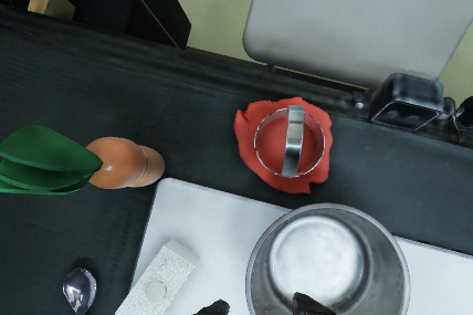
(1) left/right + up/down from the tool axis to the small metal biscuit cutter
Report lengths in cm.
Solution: 1.8 centimeters to the right, 8.4 centimeters up.
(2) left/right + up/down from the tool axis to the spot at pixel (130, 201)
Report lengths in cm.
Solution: 12.8 centimeters to the left, 5.0 centimeters up.
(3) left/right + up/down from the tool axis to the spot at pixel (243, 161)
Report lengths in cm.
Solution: 1.9 centimeters to the left, 8.8 centimeters up.
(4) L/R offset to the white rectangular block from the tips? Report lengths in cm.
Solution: 7.8 centimeters to the left.
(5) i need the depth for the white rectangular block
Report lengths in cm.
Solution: ~23.2 centimeters.
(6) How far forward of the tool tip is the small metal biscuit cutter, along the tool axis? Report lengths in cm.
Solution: ~2.2 centimeters.
